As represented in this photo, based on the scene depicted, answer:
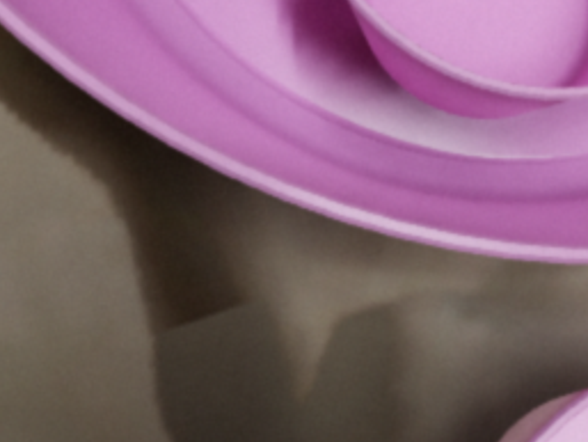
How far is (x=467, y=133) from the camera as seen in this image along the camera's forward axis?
19.7cm

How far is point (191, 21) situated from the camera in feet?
0.673

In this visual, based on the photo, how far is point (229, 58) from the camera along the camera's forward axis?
20.4cm

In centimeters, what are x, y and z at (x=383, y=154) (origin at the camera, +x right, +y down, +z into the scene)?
(2.1, -1.5, 19.9)

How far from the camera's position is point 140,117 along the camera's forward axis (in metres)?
0.124

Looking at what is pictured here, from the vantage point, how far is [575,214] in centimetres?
16.3

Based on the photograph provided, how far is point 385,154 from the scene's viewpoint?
19.9cm

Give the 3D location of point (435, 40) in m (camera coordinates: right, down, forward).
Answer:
(0.033, -0.042, 0.198)

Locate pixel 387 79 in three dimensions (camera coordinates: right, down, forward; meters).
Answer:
(0.022, -0.033, 0.199)

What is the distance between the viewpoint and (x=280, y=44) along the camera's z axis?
201 mm

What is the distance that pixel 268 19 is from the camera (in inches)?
7.95

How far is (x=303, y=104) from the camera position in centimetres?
20.1
